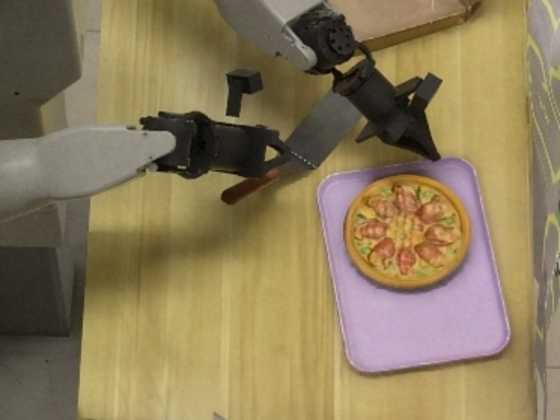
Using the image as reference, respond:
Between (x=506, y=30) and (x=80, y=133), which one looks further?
(x=506, y=30)

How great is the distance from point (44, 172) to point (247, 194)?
32.1 cm

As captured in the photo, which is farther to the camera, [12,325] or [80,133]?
[12,325]

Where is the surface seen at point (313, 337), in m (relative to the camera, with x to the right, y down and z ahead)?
(0.045, 0.169, 4.334)

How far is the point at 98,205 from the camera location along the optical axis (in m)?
4.440

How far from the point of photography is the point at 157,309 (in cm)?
436.0

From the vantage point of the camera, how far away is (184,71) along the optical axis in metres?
4.543

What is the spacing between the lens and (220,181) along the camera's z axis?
445.5 cm

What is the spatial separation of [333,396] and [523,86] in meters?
0.541

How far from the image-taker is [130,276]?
4386 millimetres

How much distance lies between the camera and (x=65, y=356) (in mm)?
4883

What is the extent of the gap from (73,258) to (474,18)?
2.565ft

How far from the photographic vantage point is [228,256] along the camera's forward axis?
14.427 feet

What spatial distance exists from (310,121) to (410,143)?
0.171 m

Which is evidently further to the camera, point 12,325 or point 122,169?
point 12,325

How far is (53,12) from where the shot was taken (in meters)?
4.070

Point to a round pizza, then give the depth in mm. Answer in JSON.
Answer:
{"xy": [404, 216], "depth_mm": 4404}

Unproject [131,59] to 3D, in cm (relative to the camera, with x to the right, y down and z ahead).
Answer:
(-20.6, -20.9, 455.4)
